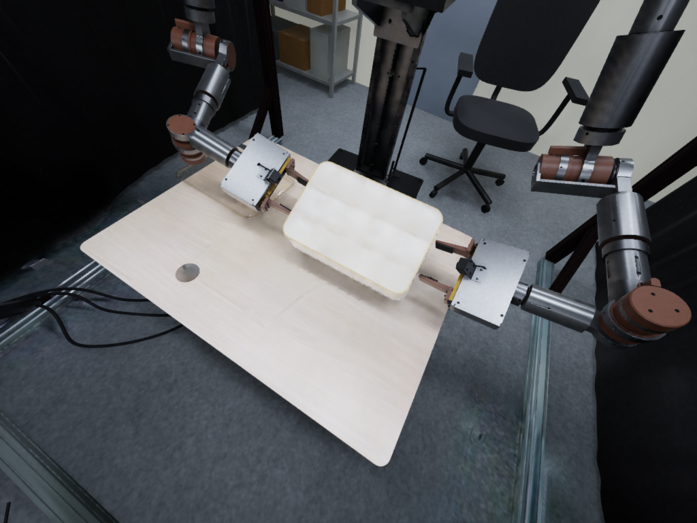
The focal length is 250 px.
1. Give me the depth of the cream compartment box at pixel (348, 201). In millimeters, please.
516
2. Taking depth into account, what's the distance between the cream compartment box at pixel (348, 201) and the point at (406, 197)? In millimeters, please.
115
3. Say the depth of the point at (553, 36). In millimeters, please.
1348
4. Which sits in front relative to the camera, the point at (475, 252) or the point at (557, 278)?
point at (475, 252)
